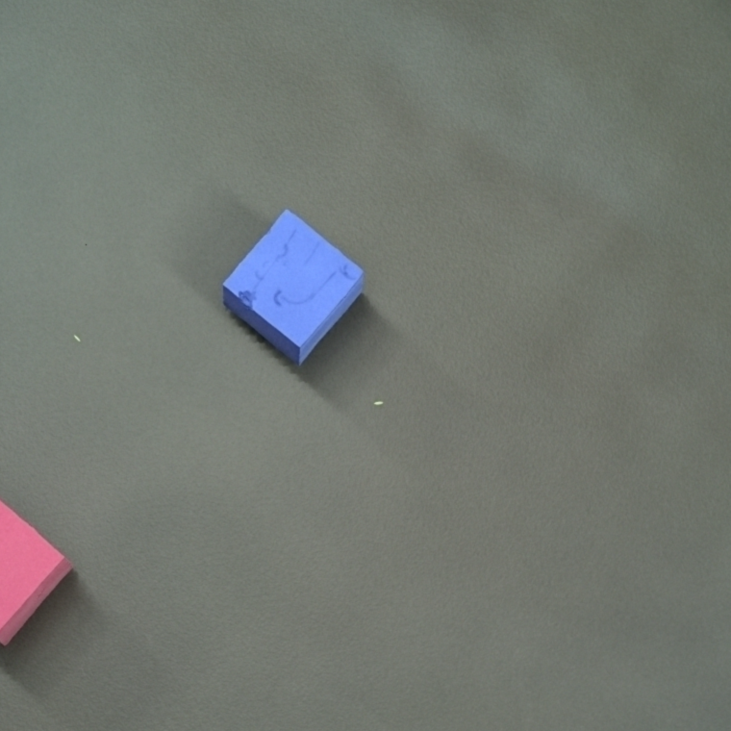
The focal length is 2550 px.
- Please tell me the depth of the point at (150, 521) as seen from the camera.
- Approximately 1.49 m.
- Please tell me the depth of the blue block at (287, 267) as seen from the camera.
- Approximately 1.46 m.
- Please tell me the depth of the point at (708, 33) as seen from the camera.
- Approximately 1.56 m.
